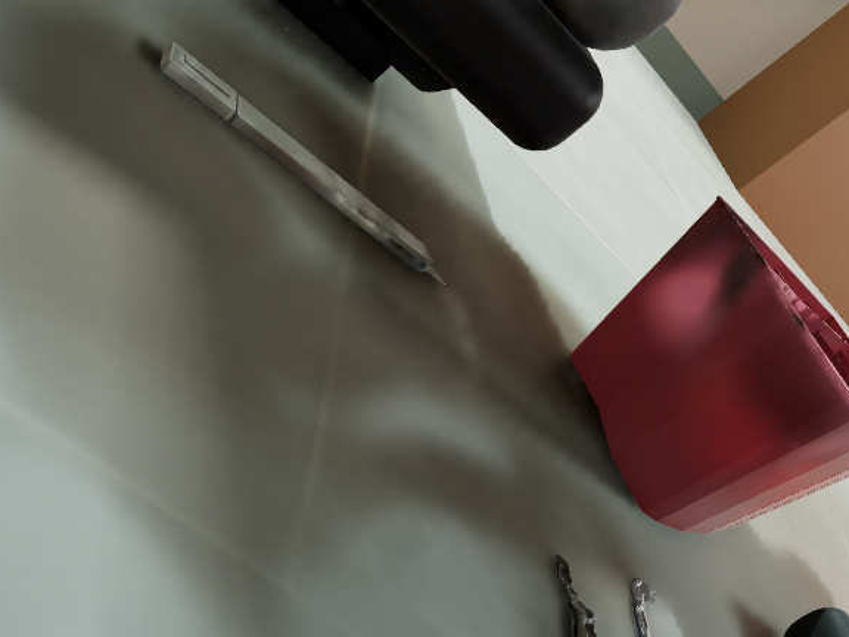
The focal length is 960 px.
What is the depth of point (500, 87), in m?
0.548
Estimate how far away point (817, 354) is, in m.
0.468
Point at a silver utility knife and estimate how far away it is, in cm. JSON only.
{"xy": [305, 170], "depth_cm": 43.3}
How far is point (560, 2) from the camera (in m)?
0.539
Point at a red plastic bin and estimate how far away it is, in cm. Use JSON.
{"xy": [755, 384], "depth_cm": 48.9}
